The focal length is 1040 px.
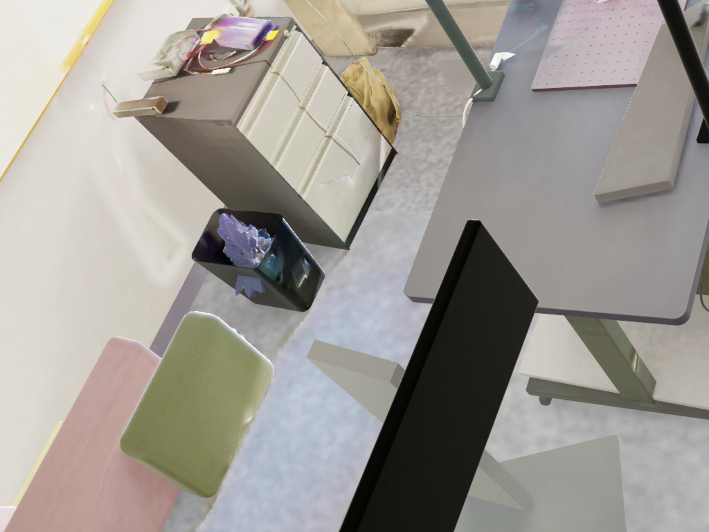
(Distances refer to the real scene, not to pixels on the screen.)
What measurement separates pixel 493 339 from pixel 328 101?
182.8 cm

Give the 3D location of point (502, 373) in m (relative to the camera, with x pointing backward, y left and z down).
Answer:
(-1.597, -0.227, 0.164)

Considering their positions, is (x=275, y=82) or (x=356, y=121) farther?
(x=356, y=121)

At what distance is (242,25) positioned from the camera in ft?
10.253

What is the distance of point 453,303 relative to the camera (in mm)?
1467

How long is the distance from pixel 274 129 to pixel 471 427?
1.726m

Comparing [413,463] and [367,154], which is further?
[367,154]

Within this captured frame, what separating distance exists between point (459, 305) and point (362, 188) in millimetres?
1989

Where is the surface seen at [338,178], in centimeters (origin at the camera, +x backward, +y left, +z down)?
(-334.3, 5.0, -28.2)

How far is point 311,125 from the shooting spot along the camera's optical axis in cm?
321.3

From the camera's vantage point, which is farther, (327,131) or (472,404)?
(327,131)

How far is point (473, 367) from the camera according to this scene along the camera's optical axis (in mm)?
1527

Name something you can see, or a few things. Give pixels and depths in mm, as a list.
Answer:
- filing cabinet drawer (295, 64): 3123 mm
- shiny purple block (246, 32): 3094 mm
- small elongated block (130, 107): 3179 mm

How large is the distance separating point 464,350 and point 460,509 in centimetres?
24.1

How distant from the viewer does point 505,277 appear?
1.576 m

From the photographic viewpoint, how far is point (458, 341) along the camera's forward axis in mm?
1486

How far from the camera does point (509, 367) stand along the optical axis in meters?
1.613

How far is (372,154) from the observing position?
3.458 metres
